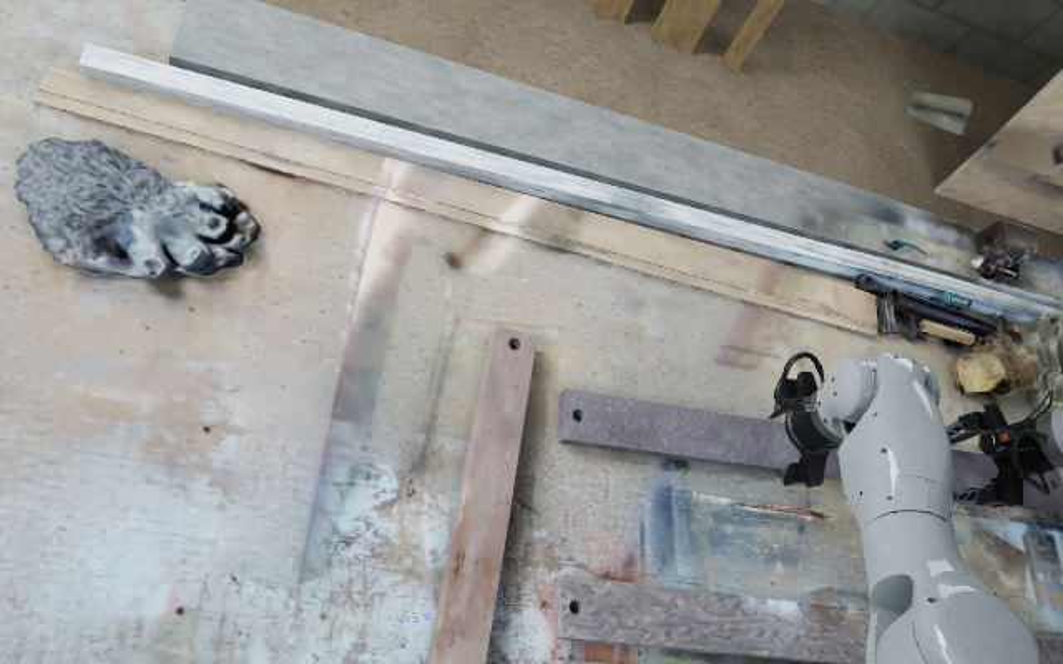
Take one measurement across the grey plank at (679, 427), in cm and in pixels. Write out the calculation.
Physical size ≈ 7.4 cm
Edges: (675, 459), (682, 406)
Size in the image = sqrt((682 - 675)^2 + (459 - 406)^2) = 53 px
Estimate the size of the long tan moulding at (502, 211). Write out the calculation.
Physical size ≈ 123.6 cm
Edges: (38, 84), (876, 313)
Size in the image = sqrt((876 - 38)^2 + (313 - 84)^2) = 869 px
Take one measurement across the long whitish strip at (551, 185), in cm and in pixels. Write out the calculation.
Physical size ≈ 155.4 cm
Edges: (81, 58), (1044, 318)
Size in the image = sqrt((1044 - 81)^2 + (318 - 58)^2) = 997 px
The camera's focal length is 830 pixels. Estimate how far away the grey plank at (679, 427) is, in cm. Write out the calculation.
Distance from the camera = focal length * physical size / size in the image = 830 * 7.4 / 53 = 115.9 cm
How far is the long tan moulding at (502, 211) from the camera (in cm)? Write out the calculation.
Distance from the camera = focal length * physical size / size in the image = 830 * 123.6 / 869 = 118.1 cm
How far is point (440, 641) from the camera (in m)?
0.89
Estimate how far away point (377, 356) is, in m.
1.02
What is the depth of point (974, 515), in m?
1.28
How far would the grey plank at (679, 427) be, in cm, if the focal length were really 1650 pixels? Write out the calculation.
Distance from the camera = focal length * physical size / size in the image = 1650 * 7.4 / 53 = 230.4 cm
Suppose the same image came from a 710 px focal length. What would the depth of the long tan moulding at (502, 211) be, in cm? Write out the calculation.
Distance from the camera = focal length * physical size / size in the image = 710 * 123.6 / 869 = 101.0 cm
